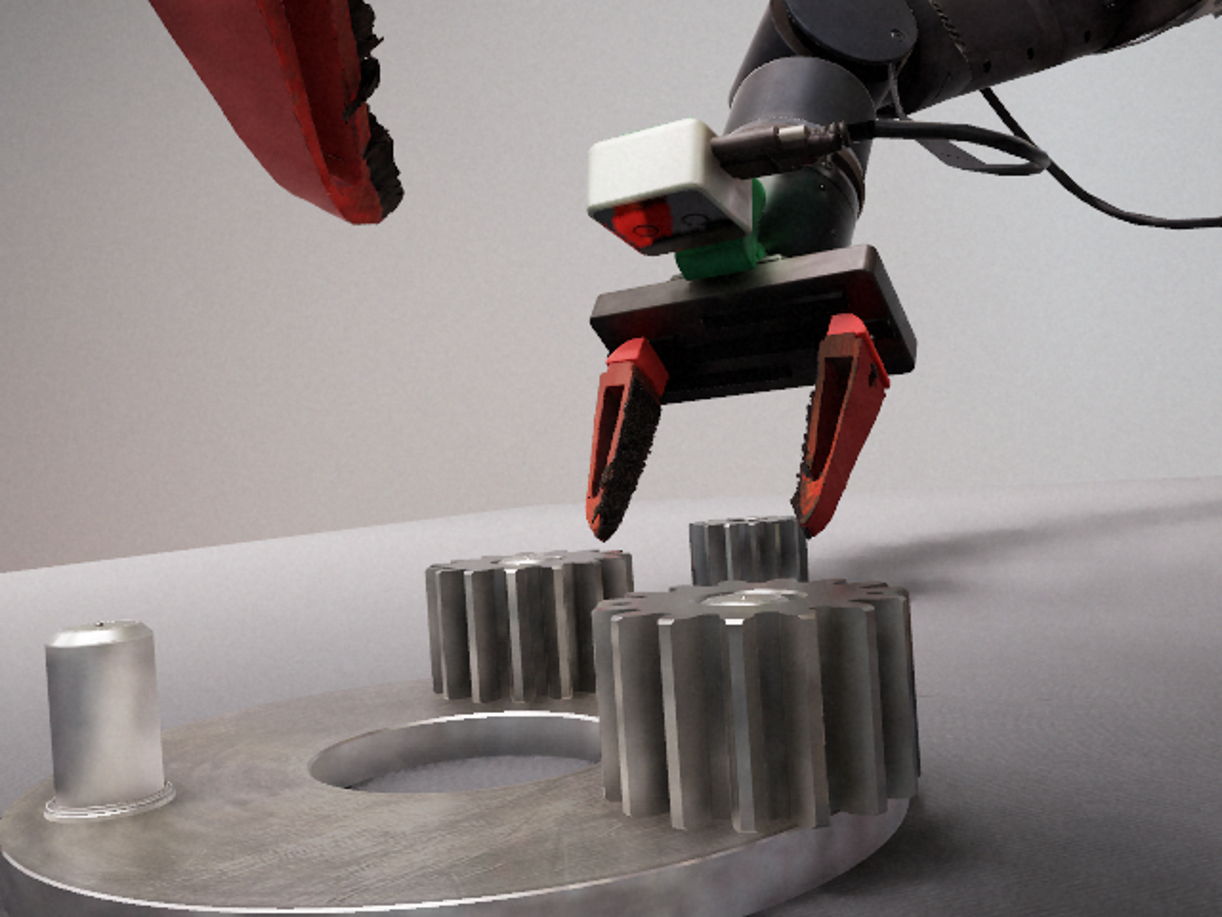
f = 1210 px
Prompt: How wide should I open the fingers to get around the silver planetary gear seen at column 835, row 728?
Response: About 4.1 cm

Prompt: How far away from the viewer does the silver planetary gear seen at column 835, row 728 sit?
Response: About 14.9 cm

